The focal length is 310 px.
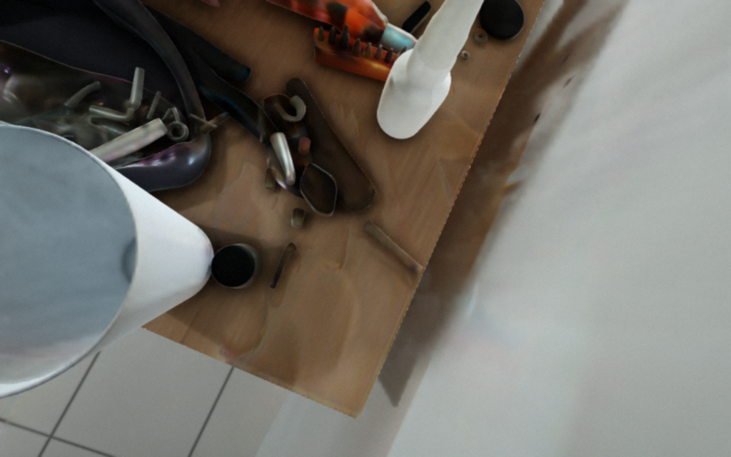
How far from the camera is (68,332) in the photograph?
0.13 metres

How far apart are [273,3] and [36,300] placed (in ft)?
0.77

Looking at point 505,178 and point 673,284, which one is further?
point 505,178

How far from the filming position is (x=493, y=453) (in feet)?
0.48

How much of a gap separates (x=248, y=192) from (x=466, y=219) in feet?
0.74

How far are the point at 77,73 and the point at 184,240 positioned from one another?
0.479ft

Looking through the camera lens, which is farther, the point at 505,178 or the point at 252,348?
the point at 505,178

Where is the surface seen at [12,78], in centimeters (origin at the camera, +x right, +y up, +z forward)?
(-20.5, 8.7, 17.8)

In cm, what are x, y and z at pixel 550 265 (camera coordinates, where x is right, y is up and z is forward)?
(10.7, -2.1, 17.8)

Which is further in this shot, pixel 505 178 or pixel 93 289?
pixel 505 178

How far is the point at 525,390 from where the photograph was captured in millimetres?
149

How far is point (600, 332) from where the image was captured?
13.0 cm

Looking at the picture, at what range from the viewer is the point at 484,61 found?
25.4cm

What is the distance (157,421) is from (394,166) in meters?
1.06

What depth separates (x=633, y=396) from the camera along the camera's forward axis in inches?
4.21

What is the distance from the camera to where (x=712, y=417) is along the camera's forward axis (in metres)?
0.09

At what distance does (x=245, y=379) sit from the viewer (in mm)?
919
